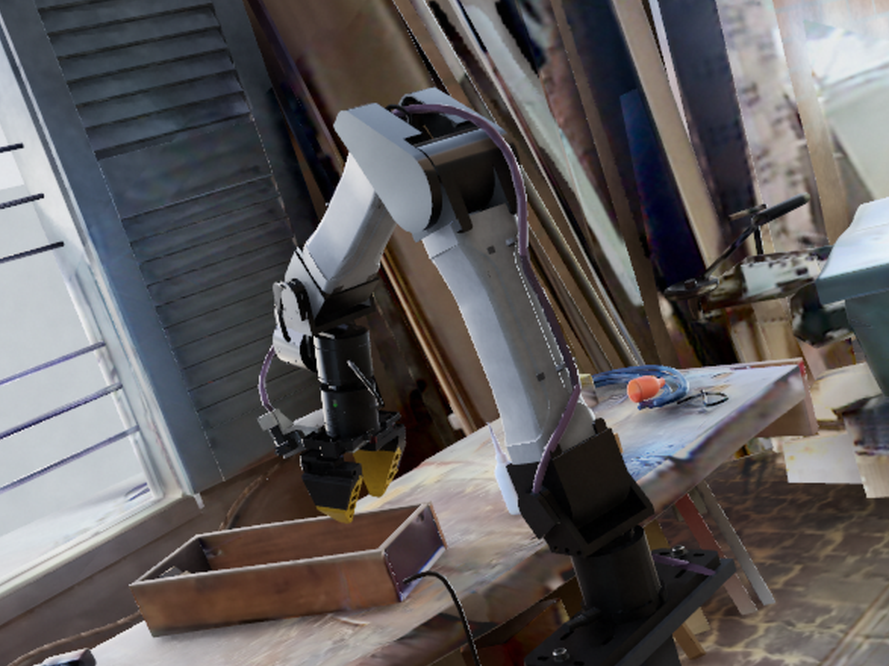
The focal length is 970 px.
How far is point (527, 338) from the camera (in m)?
0.743
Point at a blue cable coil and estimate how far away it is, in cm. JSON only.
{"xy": [638, 394], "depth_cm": 137.9}
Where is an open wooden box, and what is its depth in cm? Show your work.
Pixel: (218, 588)
Edges: (131, 592), (448, 547)
Span in pixels = sqrt((448 - 131)**2 + (592 - 547)**2) = 320 px
Physical span ~ 37.2 cm
Distance = focal length * physical span / span in pixels = 970 * 37.2 / 320 = 112.8 cm
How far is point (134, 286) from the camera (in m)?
1.826
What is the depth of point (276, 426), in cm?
104.9
